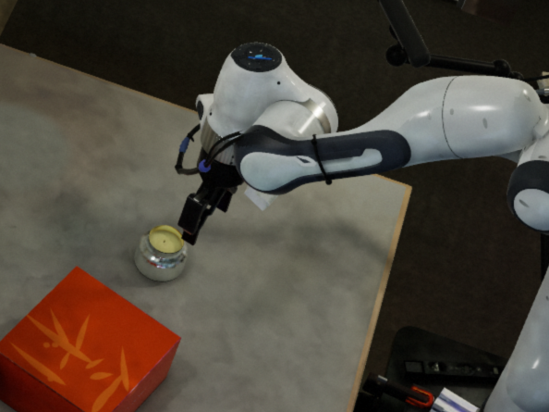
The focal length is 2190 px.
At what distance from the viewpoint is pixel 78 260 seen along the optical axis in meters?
3.474

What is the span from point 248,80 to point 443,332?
65.61 inches

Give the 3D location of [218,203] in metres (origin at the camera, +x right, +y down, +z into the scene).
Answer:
(-0.082, -0.004, 3.197)

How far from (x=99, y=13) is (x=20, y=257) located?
5.160ft

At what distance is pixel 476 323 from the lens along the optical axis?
4.611 meters

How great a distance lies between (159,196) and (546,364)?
0.855 m

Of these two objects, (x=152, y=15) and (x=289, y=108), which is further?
(x=152, y=15)

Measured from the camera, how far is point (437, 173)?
15.976 feet

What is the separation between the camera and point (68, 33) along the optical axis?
4.869 m

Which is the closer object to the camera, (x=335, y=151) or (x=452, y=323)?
(x=335, y=151)

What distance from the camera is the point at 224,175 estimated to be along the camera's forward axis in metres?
3.141

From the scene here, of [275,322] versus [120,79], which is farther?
[120,79]

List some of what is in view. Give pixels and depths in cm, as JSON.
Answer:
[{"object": "orange box", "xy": [75, 383], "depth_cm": 319.1}, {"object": "silver jar", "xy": [156, 246], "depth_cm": 347.0}]

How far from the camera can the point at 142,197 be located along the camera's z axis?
141.45 inches

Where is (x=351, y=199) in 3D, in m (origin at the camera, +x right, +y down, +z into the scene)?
(0.131, -0.011, 3.705)

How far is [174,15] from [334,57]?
0.380 metres

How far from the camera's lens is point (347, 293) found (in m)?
3.568

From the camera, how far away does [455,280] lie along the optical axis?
4.674 meters
